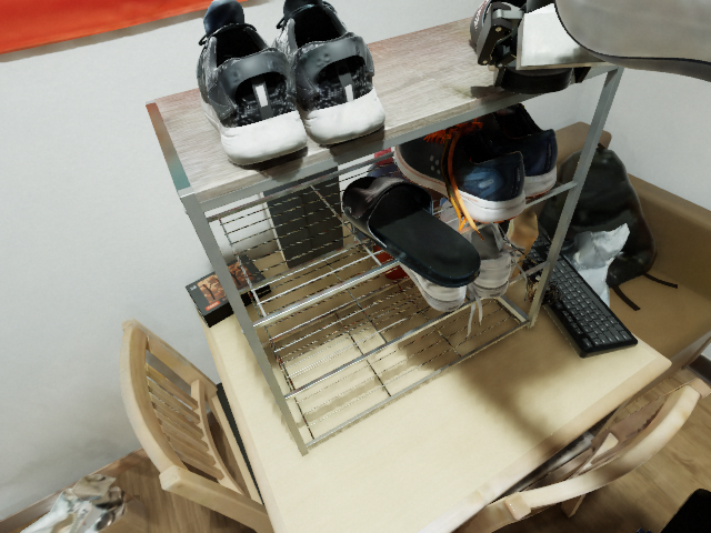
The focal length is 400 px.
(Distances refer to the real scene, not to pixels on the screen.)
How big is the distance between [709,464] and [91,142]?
2127 mm

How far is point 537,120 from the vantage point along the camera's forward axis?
1558 mm

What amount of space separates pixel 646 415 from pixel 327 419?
0.69 metres

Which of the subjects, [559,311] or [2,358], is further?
[2,358]

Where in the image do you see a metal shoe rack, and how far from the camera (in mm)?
(416,78), 550 mm

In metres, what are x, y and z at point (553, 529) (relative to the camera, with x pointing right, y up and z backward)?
(0.650, -0.861, -1.318)

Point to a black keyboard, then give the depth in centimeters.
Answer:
(570, 307), 99.7 centimeters

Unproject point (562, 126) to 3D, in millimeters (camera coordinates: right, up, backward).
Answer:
(852, 578, -1653)

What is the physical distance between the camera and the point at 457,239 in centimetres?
58.5

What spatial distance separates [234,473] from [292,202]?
1.12 meters

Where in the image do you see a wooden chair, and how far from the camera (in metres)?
(158,428), 0.832 metres

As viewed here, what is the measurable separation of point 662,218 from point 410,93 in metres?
1.35

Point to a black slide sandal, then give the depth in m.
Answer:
(430,240), 0.588 m

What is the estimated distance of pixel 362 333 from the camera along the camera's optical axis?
40.54 inches

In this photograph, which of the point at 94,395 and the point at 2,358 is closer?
the point at 2,358

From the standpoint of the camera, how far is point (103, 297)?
1.12 meters

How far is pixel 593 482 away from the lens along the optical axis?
0.65 metres

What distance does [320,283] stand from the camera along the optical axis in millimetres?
1171

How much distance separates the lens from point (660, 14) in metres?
0.19

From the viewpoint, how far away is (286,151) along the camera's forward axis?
0.39 metres

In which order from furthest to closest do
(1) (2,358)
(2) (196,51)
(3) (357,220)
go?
(1) (2,358) → (2) (196,51) → (3) (357,220)

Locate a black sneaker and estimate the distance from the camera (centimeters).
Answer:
(226, 70), 35.3 centimeters
